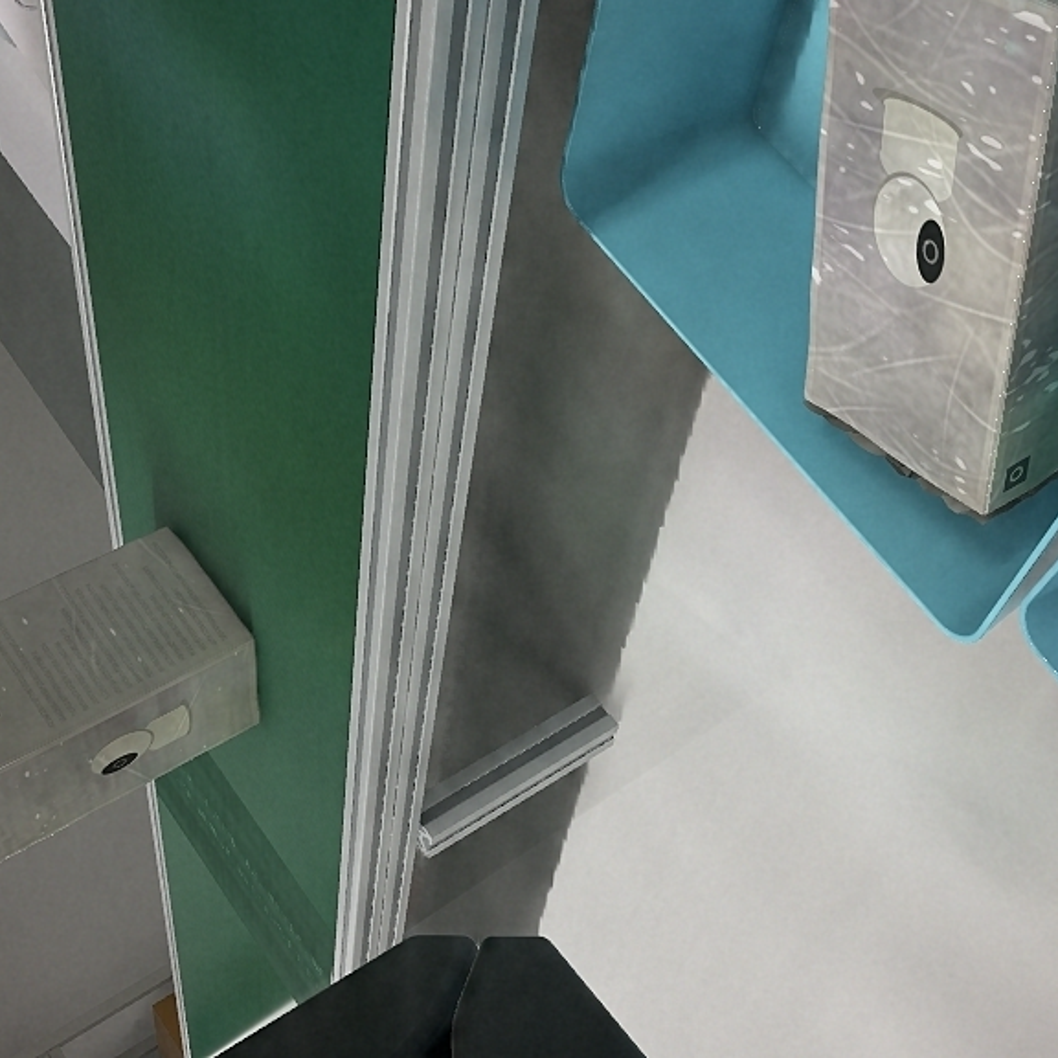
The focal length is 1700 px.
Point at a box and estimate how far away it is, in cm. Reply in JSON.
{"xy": [74, 728], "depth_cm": 88.5}
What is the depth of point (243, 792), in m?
1.123
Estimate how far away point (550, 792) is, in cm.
118.4
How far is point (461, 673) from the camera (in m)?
1.220
